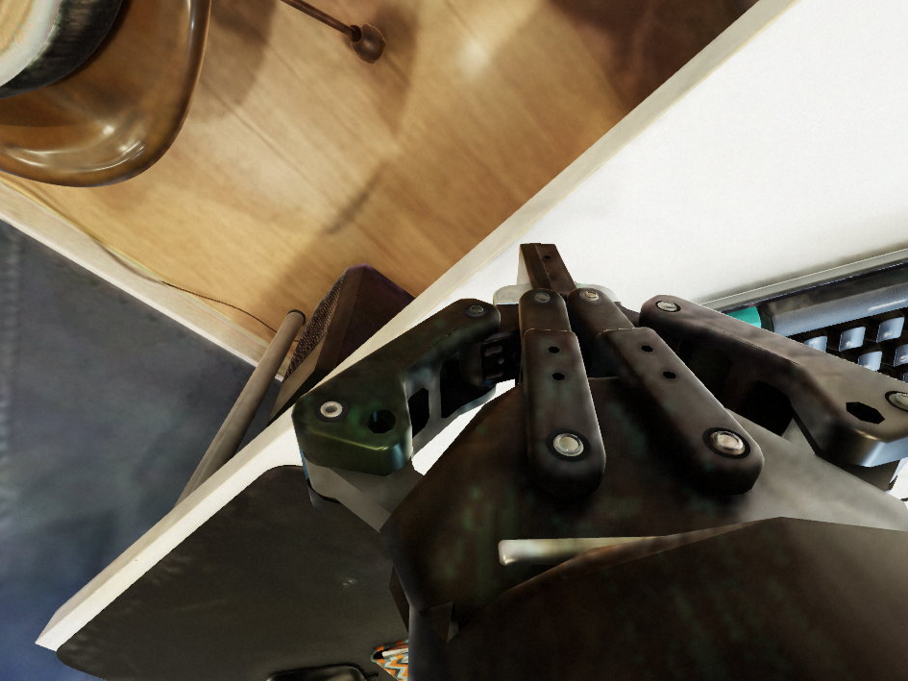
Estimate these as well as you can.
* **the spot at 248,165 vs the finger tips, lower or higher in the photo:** Higher.
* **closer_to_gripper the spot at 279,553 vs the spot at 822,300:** The spot at 822,300.
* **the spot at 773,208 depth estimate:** 258 mm.
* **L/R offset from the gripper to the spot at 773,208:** 147 mm right.
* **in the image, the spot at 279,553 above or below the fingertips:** Below.
